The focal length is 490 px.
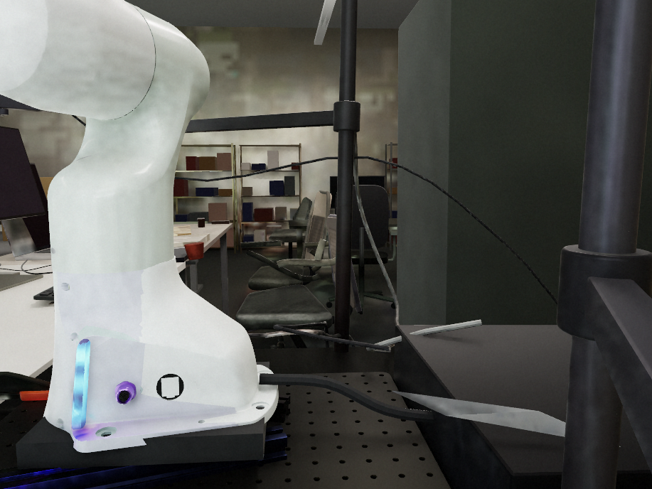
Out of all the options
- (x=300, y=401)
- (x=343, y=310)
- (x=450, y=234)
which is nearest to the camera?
(x=300, y=401)

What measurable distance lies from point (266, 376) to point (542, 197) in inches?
42.63

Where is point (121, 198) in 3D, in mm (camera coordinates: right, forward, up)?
(-177, 418, 40)

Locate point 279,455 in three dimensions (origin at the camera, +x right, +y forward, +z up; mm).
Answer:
(-44, 463, -200)

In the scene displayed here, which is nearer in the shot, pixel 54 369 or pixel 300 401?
pixel 54 369

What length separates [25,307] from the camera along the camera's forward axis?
1.163 m

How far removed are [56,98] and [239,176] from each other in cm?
53.4

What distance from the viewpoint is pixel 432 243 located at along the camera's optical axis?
1446 mm

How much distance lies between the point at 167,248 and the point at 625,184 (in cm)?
37.3

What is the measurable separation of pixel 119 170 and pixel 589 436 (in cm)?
39.6

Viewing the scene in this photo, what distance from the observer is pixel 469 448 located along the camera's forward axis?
40.7 centimetres

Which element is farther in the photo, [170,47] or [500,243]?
[500,243]

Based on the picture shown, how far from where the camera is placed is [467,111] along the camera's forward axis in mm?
1280

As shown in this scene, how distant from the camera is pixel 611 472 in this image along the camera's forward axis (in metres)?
0.260

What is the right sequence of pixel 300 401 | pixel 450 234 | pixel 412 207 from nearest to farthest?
pixel 300 401 < pixel 450 234 < pixel 412 207

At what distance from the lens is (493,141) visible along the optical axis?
4.251 feet

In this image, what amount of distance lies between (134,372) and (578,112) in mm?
1304

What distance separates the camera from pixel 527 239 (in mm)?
1337

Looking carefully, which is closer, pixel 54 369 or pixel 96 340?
pixel 96 340

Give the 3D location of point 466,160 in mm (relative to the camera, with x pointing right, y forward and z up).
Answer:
(373, 1295, 222)

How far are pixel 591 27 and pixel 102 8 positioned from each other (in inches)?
51.82

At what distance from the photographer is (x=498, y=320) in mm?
1359

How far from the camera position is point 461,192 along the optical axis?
4.280 feet
